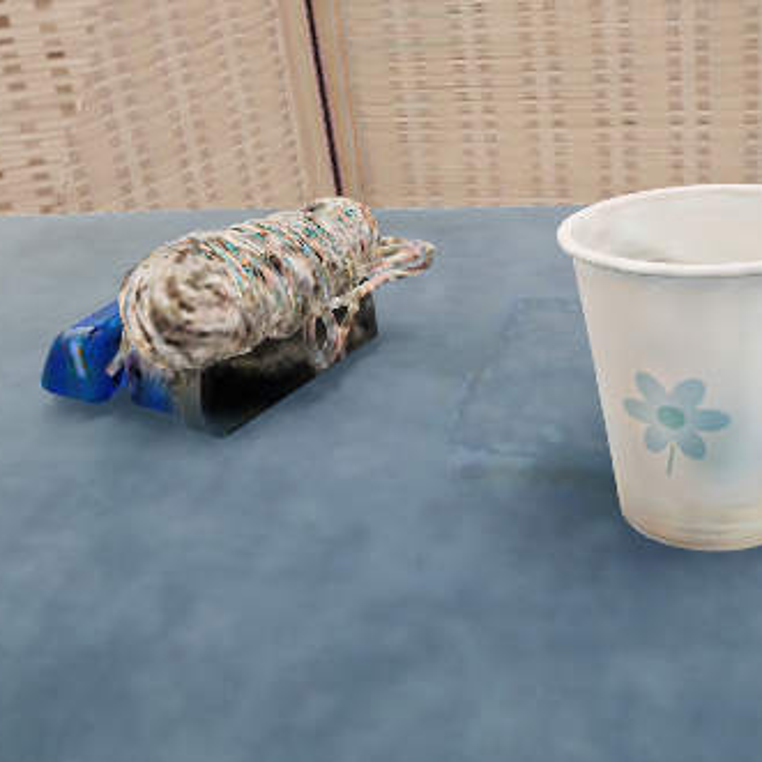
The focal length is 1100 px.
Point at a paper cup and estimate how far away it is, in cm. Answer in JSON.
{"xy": [756, 325], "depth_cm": 25.2}
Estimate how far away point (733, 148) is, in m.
0.938
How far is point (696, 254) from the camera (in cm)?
31.2
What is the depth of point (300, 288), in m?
0.370
